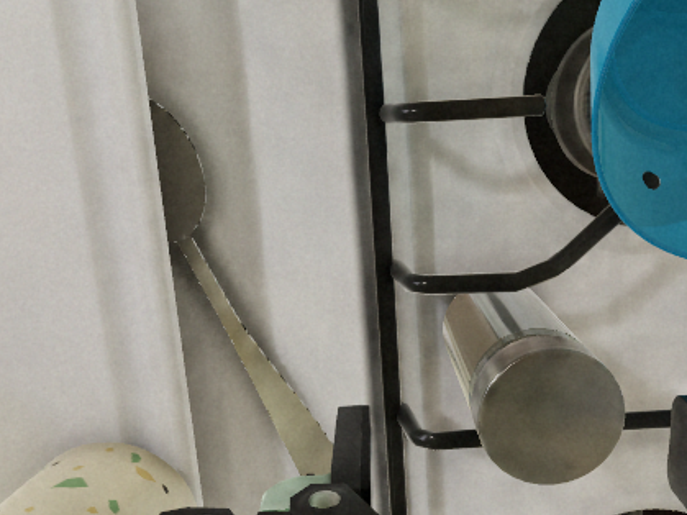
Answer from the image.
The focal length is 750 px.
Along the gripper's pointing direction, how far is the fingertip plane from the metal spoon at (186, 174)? about 11.6 cm
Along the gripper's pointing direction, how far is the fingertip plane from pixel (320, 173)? about 12.0 cm
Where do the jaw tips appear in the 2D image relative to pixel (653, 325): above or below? below
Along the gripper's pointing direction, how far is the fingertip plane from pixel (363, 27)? about 12.1 cm
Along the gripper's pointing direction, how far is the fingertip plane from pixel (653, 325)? about 14.5 cm
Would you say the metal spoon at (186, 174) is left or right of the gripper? left
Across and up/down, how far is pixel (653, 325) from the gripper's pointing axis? right by 8.8 cm, then down by 2.2 cm
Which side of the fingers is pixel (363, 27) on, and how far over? left by 3.3 cm
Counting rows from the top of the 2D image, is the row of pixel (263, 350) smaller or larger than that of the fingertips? smaller
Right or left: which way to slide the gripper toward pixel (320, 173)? left
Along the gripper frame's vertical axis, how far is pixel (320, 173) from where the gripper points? up by 4.3 cm
